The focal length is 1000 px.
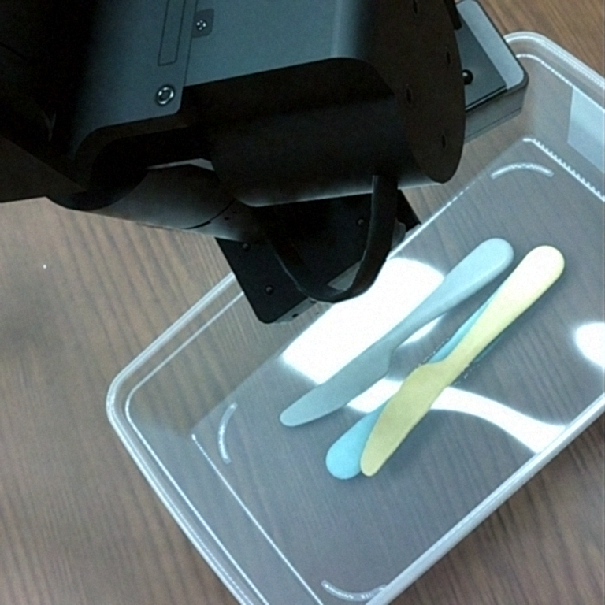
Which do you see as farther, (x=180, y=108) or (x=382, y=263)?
(x=382, y=263)

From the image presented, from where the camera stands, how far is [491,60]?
34.9 centimetres

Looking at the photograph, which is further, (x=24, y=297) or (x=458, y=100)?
(x=24, y=297)

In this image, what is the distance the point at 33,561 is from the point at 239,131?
1.433 feet

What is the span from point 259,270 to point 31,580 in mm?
333

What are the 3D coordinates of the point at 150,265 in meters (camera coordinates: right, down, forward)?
(-0.101, -0.024, 0.668)

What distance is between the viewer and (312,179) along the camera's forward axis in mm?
271

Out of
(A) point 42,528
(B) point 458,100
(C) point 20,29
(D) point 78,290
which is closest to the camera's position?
(C) point 20,29

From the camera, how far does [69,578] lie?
0.61 m

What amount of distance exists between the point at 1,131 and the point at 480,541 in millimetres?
405

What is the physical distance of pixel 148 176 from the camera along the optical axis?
0.931 feet

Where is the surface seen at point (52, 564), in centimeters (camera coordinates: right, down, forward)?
(-15.4, 16.1, 61.8)

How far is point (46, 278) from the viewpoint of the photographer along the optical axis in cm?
68.5

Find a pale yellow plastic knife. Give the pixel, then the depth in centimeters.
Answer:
(530, 277), 58.7 centimeters

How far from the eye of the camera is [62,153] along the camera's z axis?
0.26 metres

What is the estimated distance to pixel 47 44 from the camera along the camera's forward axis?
0.779ft

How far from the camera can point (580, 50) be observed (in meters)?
0.64

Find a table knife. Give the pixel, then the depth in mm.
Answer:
(380, 355), 599 mm

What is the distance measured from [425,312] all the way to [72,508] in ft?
0.82
